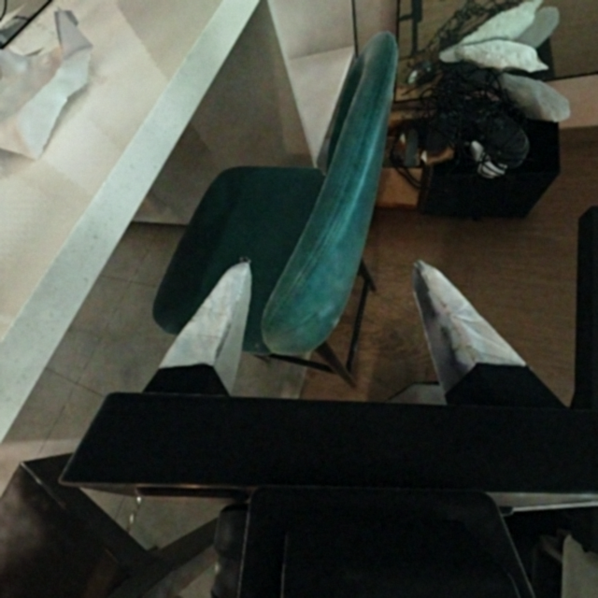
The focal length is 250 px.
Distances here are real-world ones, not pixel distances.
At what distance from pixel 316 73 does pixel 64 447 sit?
1.964 meters

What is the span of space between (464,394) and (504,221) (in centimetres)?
121.7

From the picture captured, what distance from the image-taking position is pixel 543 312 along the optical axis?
82.3 centimetres

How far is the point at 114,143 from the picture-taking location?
0.949 ft

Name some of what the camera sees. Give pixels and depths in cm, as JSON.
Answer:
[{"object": "white crumpled sheet", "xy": [27, 133], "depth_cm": 35.1}, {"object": "black crate", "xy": [519, 171], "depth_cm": 101.6}, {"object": "teal bar stool", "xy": [311, 257], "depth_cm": 18.2}]

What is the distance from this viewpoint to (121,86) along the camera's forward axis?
35.3cm

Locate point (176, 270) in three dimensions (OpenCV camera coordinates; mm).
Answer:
(-254, -59, 510)

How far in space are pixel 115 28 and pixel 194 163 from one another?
0.413m

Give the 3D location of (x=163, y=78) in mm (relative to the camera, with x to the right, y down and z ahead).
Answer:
(-176, -286, 319)

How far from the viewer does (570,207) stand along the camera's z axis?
919 mm

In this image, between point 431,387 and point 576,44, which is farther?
point 576,44

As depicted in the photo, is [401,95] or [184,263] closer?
[184,263]

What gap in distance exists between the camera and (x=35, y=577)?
39.8 cm

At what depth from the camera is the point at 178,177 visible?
0.995m

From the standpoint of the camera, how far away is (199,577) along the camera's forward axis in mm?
824

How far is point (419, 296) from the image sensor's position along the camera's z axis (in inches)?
4.40

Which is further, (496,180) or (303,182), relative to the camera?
(496,180)

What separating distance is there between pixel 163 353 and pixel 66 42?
1.104 metres
